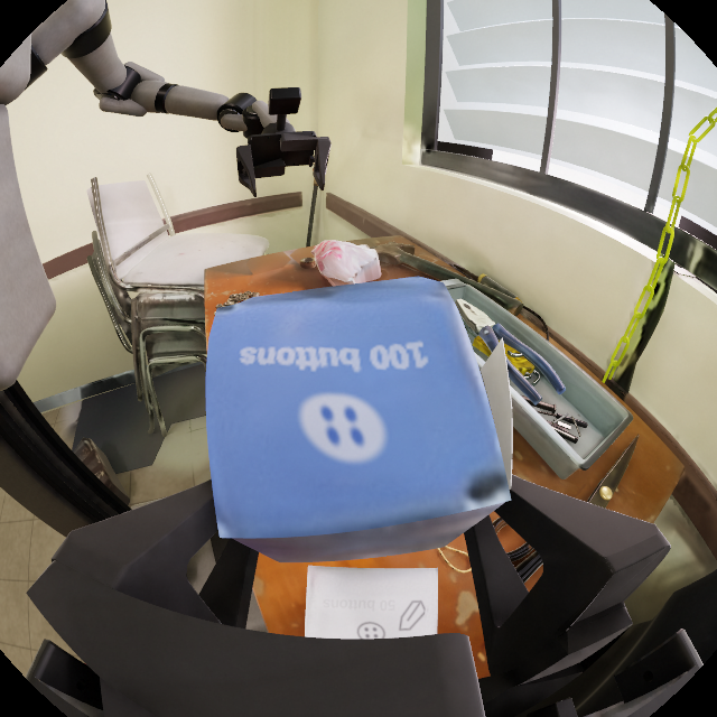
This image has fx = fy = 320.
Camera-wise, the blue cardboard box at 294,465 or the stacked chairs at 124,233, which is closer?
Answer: the blue cardboard box
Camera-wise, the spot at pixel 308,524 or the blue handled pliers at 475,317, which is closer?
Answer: the spot at pixel 308,524
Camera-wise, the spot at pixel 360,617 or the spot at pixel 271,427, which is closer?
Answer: the spot at pixel 271,427
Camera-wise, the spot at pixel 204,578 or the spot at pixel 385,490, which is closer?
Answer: the spot at pixel 385,490
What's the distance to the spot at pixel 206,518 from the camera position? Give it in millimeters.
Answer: 61 millimeters
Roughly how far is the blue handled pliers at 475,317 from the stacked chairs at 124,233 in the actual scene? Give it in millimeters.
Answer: 1039 millimeters
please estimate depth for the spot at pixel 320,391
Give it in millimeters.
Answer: 76 millimeters
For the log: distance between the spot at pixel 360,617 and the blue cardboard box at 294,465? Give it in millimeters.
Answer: 126 millimeters
